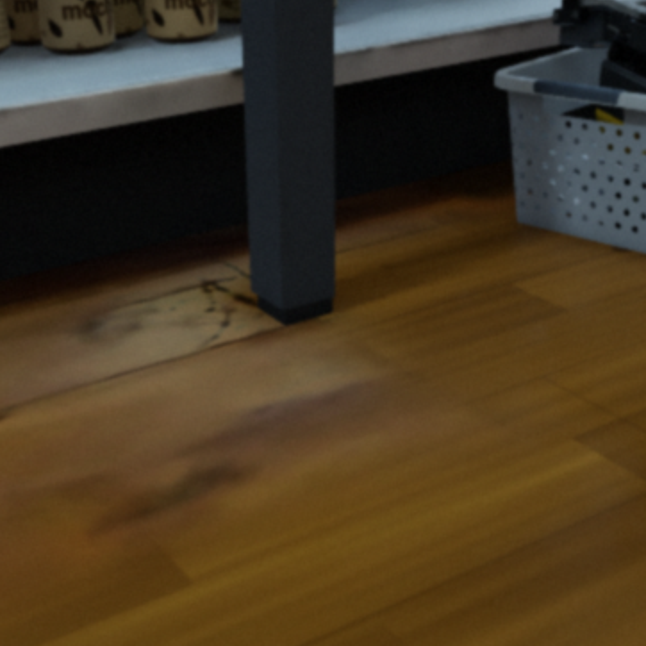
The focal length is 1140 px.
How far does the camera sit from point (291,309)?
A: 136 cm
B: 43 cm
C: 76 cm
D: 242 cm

C

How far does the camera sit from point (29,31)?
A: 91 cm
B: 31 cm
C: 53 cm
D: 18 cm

A

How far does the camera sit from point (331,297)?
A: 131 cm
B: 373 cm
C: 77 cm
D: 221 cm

C

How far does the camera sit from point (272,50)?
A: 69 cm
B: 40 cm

A

